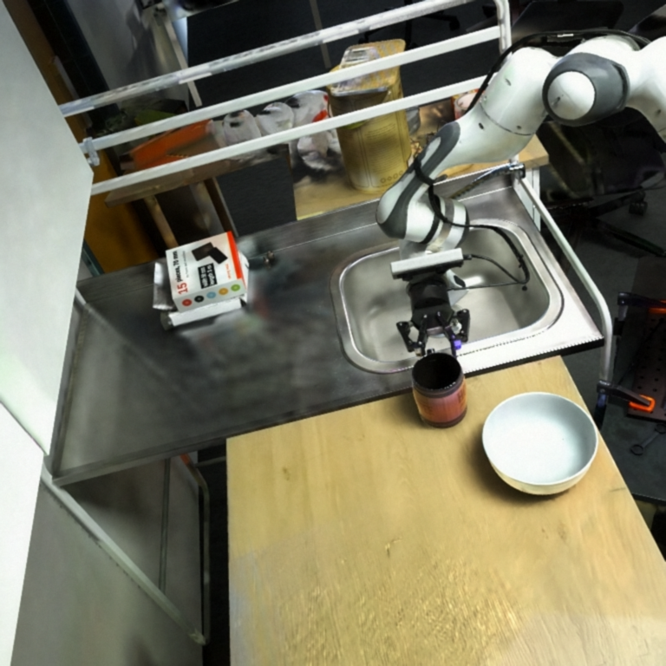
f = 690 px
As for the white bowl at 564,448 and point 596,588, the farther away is the white bowl at 564,448.
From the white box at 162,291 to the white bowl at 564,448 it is 97 cm.
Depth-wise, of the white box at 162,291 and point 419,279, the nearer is point 419,279.
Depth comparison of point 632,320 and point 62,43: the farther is point 62,43.
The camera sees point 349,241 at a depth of 167 cm.
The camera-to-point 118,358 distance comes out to 157 cm.
